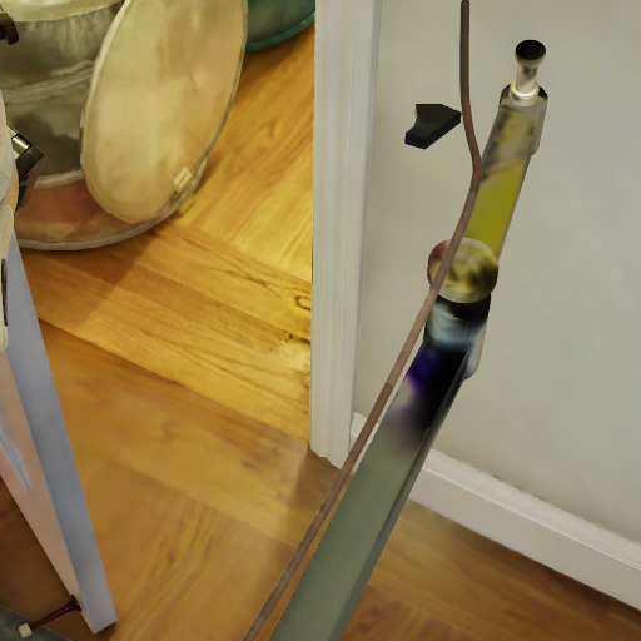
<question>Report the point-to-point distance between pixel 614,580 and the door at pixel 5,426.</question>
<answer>approx. 0.79m</answer>
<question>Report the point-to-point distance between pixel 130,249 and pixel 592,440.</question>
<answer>approx. 0.87m</answer>
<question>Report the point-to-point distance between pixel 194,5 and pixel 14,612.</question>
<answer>approx. 0.88m</answer>
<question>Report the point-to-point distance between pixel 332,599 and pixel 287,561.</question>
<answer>approx. 1.27m</answer>
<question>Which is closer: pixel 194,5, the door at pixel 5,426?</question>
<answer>the door at pixel 5,426</answer>
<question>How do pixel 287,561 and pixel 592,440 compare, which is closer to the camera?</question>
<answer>pixel 592,440</answer>
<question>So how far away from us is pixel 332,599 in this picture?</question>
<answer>approx. 0.48m</answer>
